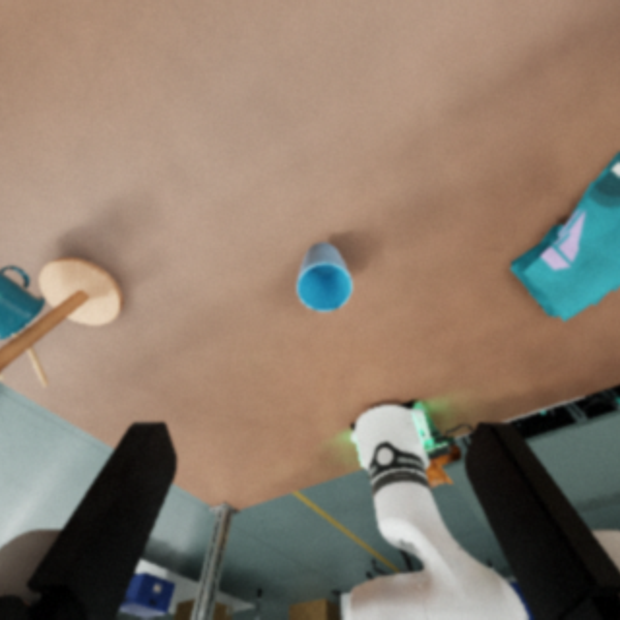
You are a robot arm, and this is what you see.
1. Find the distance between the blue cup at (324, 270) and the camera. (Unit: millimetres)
Around 517 mm.
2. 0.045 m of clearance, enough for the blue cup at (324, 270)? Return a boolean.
False
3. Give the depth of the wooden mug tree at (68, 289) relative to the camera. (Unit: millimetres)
Around 527 mm.
